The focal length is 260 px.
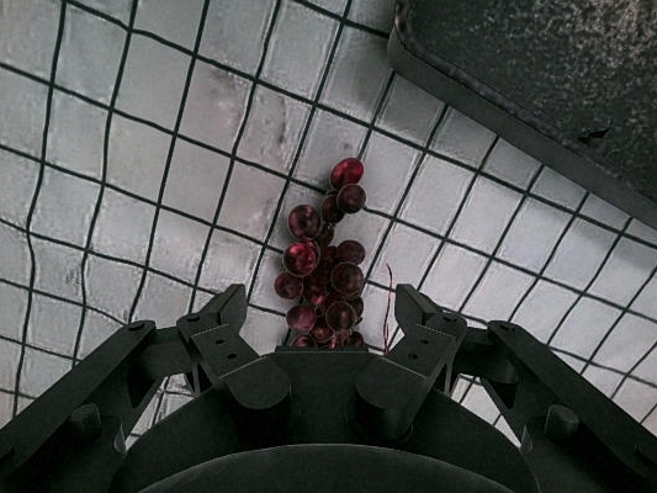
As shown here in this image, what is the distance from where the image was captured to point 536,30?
153mm

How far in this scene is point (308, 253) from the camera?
0.140 metres

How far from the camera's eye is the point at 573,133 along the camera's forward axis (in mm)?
167

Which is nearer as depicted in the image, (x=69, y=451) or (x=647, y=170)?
(x=69, y=451)

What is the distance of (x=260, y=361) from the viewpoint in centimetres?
6.4

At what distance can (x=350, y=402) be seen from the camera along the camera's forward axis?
0.062 m

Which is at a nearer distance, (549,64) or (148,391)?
(148,391)

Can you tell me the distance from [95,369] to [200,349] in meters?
0.030

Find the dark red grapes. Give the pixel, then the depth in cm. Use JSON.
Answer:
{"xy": [305, 260], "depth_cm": 13.8}

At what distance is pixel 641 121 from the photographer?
0.169 meters

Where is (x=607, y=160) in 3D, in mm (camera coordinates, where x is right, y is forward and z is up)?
(141, 139, 44)

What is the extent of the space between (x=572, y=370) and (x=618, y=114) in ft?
0.600

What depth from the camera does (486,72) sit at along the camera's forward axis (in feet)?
0.512

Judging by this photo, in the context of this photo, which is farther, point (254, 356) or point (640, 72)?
point (640, 72)

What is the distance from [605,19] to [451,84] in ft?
0.344

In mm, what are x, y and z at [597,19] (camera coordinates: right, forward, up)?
(152, 154, 129)

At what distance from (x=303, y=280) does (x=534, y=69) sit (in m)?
0.185

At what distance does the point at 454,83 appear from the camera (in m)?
0.136
